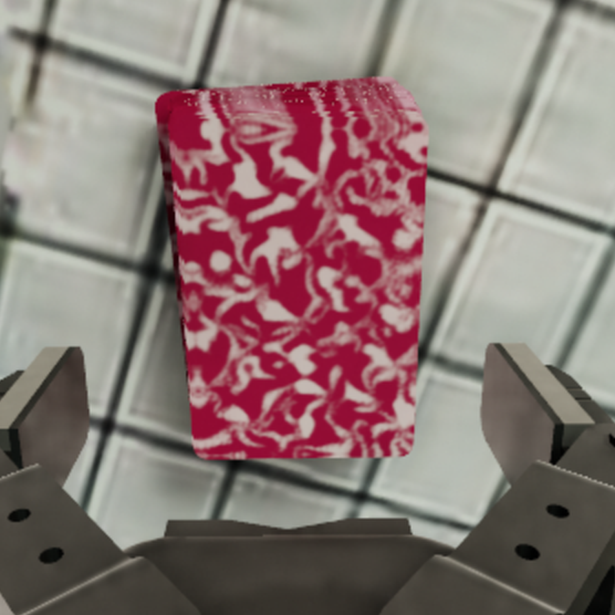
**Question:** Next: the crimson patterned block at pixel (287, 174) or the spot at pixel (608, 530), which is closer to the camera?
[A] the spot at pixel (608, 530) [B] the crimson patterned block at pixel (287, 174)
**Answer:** A

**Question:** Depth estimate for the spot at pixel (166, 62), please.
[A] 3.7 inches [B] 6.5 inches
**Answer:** B

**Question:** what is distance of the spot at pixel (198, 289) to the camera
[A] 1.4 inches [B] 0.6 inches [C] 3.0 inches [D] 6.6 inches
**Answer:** D

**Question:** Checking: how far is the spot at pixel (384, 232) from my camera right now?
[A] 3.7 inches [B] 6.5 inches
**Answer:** B

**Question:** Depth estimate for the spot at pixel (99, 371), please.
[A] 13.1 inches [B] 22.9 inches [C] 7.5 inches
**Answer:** C

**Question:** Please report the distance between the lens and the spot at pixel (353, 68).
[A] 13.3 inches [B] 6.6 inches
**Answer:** B

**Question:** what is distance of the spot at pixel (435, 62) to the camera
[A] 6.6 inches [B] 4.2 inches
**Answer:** A

